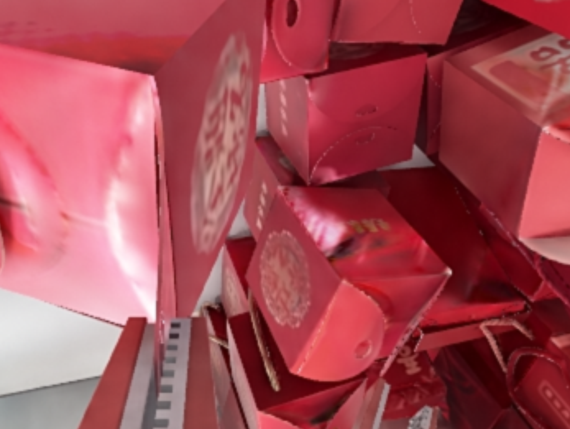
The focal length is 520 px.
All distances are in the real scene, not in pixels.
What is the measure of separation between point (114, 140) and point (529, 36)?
0.329 m

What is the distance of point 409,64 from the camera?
0.355m

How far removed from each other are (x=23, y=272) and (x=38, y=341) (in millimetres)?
428

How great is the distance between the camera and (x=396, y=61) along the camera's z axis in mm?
350

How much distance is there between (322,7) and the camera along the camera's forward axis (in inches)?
11.97

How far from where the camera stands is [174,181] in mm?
121

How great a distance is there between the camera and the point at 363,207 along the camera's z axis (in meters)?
0.389

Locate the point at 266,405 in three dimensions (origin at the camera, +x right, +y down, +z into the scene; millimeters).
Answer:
(-15, 141, 397)

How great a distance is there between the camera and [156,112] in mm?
90

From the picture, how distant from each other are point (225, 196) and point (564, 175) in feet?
0.731

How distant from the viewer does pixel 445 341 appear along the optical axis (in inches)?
18.72

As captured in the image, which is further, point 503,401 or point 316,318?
point 503,401

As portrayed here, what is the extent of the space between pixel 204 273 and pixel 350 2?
0.684 feet

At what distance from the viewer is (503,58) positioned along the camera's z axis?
0.348 metres

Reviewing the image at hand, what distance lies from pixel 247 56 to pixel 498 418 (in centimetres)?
49.6

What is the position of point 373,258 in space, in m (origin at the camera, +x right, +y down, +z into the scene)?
(0.054, 0.028, 0.346)

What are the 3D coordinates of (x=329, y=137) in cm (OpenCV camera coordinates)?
(2.9, -5.4, 37.1)

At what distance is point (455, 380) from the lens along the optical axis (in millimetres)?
585

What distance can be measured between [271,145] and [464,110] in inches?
6.12
